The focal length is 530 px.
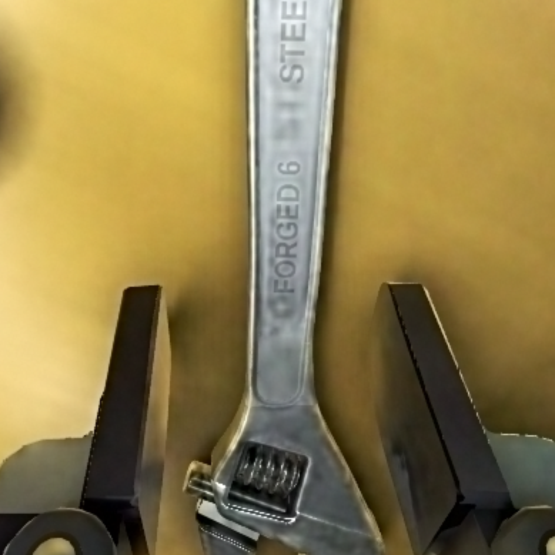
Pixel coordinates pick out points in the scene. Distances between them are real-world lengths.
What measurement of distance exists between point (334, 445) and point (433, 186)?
0.054 meters

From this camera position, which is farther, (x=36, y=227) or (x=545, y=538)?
(x=36, y=227)

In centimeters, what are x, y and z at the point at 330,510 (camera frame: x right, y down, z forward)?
(1.0, 4.7, 10.9)

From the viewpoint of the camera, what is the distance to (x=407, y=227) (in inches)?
4.14

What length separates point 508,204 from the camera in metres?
0.106

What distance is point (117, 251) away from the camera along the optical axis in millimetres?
101

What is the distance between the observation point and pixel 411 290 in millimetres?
88

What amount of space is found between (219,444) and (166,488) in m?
0.018

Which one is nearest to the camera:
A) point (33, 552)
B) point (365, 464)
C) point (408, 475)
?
point (33, 552)

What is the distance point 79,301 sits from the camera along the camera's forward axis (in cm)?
10.3

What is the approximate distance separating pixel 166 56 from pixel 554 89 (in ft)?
0.230

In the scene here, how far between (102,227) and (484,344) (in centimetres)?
8.1

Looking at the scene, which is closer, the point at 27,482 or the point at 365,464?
the point at 27,482

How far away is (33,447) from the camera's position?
0.215ft

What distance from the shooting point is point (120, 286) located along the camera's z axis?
4.05 inches

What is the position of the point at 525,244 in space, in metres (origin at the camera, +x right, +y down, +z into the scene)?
(0.048, -0.007, 0.108)

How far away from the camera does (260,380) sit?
103 mm

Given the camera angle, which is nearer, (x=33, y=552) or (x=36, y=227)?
(x=33, y=552)

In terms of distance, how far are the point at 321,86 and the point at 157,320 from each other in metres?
0.048

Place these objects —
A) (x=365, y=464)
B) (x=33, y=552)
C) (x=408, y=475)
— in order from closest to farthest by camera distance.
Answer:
(x=33, y=552) < (x=408, y=475) < (x=365, y=464)

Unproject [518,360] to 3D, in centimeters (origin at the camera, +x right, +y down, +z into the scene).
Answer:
(4.9, 1.7, 11.5)

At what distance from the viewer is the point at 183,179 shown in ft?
0.322
